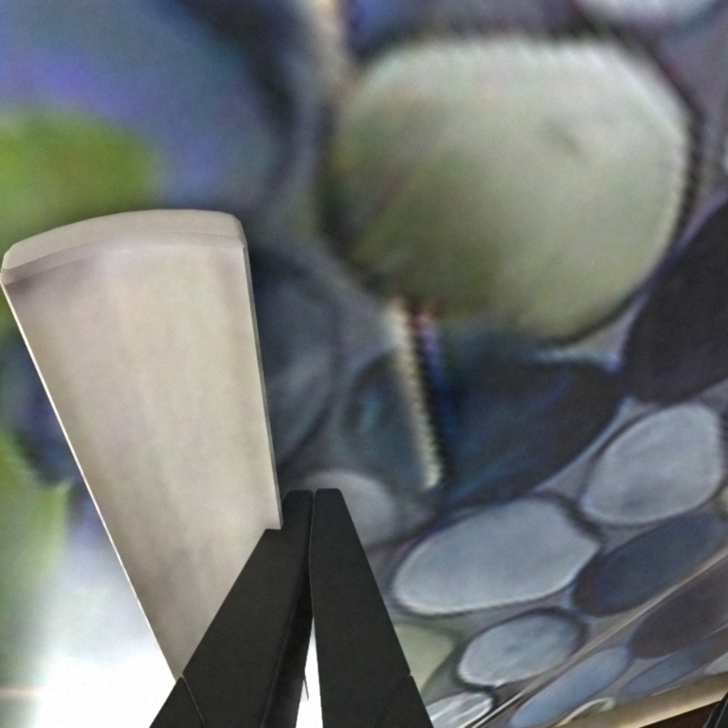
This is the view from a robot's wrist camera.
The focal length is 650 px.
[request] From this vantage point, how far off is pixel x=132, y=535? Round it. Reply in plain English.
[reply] Maybe 0.09 m.
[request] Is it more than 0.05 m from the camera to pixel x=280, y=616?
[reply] Yep
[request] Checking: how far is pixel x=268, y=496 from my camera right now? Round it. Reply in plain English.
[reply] Somewhere near 0.09 m.
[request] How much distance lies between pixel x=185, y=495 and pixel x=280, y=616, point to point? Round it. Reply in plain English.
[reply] I'd say 0.02 m.
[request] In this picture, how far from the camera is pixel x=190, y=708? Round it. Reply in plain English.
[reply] That's 0.07 m.
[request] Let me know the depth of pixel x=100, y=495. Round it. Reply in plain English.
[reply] Around 0.08 m.
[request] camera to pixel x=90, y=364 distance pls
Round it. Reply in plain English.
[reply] Approximately 0.07 m.
